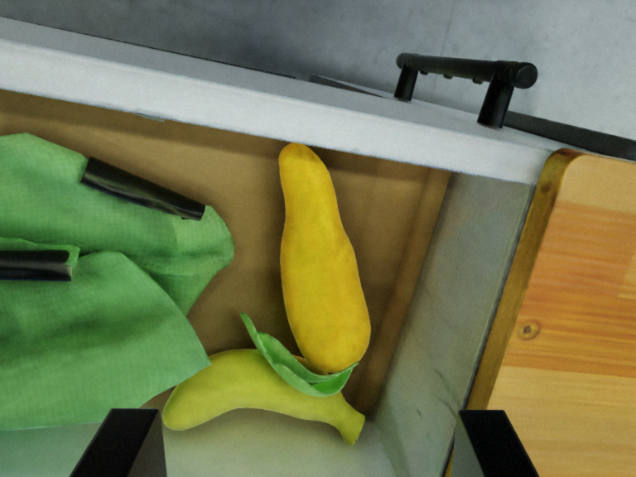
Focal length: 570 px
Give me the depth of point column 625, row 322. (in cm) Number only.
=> 20.4
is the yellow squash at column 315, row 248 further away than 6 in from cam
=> Yes
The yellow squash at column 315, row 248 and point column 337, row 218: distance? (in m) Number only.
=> 0.015
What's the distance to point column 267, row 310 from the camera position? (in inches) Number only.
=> 10.8
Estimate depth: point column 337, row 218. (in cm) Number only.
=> 22.9
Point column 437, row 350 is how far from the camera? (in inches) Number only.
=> 9.5
